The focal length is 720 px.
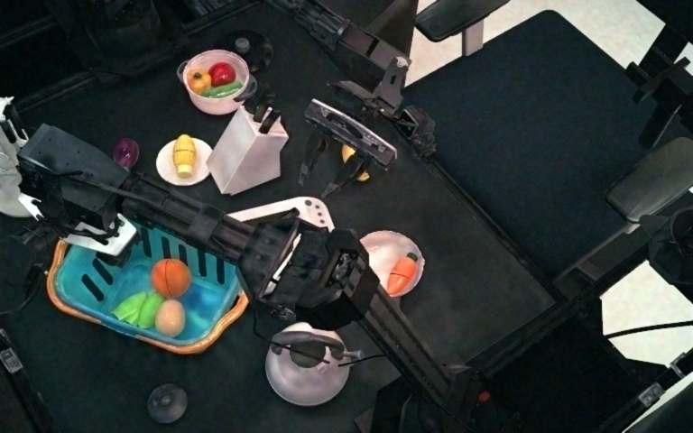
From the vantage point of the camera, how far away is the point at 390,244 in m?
1.19

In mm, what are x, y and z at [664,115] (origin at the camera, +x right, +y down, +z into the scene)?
(462, -146, 1047)

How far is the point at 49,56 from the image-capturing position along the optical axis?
1.37m

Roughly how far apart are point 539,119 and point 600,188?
21.2cm

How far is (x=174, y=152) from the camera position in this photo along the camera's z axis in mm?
1228

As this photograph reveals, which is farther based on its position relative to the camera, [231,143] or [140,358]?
[231,143]

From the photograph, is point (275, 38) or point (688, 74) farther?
point (275, 38)

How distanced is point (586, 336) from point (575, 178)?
1.706 ft

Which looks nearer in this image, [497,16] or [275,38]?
[275,38]

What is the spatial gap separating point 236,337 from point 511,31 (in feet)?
3.60

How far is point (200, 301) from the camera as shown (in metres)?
1.12

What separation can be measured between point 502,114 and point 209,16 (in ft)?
2.22

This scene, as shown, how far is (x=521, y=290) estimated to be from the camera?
115.9cm

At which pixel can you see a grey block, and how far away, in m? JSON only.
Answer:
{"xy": [240, 153], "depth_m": 1.160}

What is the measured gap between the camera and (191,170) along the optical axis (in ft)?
4.02

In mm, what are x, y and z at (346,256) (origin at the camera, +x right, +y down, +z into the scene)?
(0, 39, 705)

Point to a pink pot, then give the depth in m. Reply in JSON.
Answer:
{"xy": [212, 103], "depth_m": 1.278}

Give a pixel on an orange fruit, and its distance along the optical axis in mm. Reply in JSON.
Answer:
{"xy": [182, 281], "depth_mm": 1090}

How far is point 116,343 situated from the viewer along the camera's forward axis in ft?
3.56

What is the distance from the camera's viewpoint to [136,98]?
4.354ft
